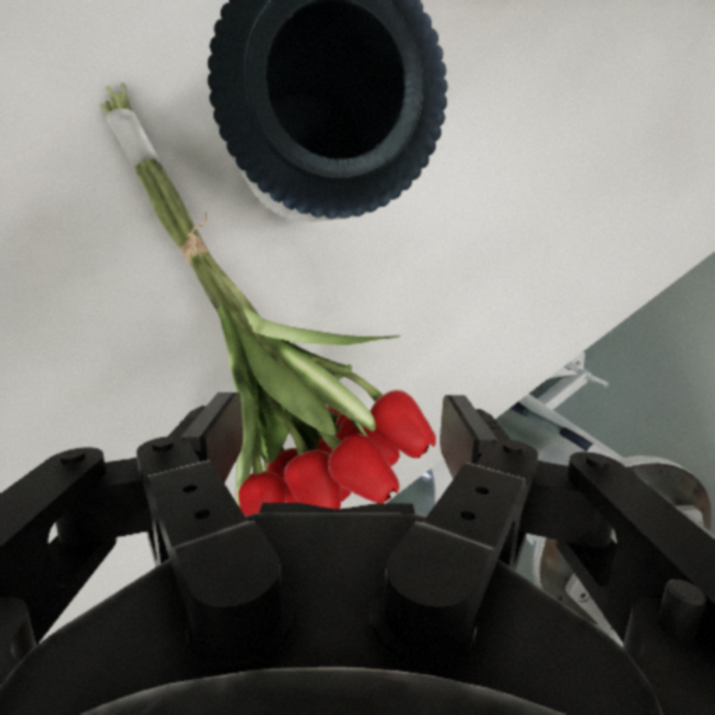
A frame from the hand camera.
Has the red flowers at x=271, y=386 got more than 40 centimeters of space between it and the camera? no
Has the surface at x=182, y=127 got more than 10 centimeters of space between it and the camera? yes
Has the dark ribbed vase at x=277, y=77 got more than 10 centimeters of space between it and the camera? yes
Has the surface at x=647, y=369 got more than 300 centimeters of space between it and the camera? no
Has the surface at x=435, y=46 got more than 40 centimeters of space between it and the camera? no
